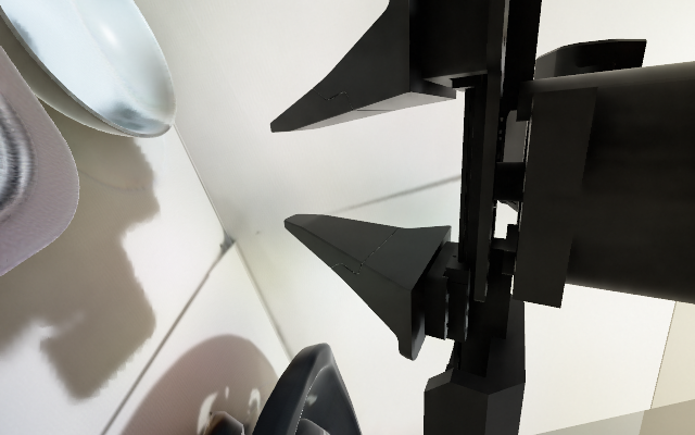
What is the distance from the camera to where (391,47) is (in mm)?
70

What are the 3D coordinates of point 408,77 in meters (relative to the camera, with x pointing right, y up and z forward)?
(0.014, 0.033, 0.069)

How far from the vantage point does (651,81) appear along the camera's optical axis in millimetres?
61

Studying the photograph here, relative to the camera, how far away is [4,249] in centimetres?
9.3

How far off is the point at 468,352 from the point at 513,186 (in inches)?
2.58

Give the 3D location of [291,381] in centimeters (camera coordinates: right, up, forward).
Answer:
(-3.8, -11.1, 20.2)

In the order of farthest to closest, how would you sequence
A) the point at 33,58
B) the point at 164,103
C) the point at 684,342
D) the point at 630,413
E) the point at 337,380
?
the point at 630,413, the point at 684,342, the point at 337,380, the point at 164,103, the point at 33,58

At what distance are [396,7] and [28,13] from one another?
9.75 inches

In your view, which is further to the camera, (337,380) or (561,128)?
(337,380)

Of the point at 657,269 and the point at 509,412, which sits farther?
the point at 509,412

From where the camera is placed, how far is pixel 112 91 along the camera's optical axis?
226 millimetres

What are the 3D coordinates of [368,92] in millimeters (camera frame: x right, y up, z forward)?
(6, 33, 79)

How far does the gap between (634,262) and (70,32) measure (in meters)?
0.322

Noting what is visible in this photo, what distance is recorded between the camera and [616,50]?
106 millimetres

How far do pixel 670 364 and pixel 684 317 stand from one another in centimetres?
11.3

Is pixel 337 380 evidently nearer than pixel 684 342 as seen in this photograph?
Yes

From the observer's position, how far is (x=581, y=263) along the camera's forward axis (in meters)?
0.068

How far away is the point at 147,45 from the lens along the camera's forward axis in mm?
243

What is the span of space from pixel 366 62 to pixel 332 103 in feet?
0.058

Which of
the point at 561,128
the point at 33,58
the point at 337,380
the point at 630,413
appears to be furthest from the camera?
the point at 630,413

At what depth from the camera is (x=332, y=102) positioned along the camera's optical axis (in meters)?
0.091

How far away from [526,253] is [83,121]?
0.756 feet

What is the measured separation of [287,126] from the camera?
4.50 inches
